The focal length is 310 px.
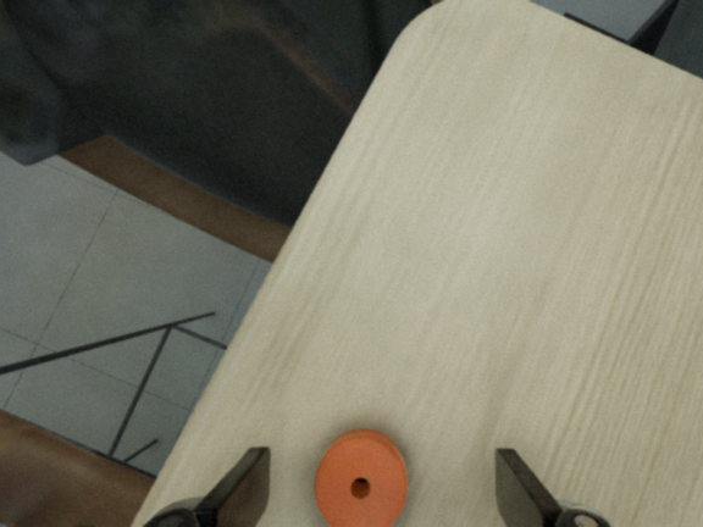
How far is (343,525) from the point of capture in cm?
12.2

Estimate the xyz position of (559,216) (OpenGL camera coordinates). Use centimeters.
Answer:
(9.7, 2.2, -13.5)

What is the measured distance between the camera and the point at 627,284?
12.8 cm

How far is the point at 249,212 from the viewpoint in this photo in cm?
41.9

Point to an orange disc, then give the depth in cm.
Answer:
(336,489), 12.4 cm

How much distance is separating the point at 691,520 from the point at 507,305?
117mm

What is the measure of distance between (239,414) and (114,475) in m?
0.397

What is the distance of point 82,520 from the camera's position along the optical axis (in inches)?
15.80

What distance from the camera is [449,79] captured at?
0.147 meters

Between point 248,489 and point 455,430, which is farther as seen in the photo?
point 455,430

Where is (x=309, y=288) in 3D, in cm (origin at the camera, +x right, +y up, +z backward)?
(-1.8, -1.1, -14.4)

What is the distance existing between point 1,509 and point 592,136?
2.233 feet

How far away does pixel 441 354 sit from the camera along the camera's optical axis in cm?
13.4

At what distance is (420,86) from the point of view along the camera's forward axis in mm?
149

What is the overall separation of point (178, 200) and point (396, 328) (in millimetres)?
389

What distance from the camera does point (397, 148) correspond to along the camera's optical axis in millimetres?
147

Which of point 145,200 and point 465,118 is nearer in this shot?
point 465,118

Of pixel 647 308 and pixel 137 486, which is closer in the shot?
pixel 647 308
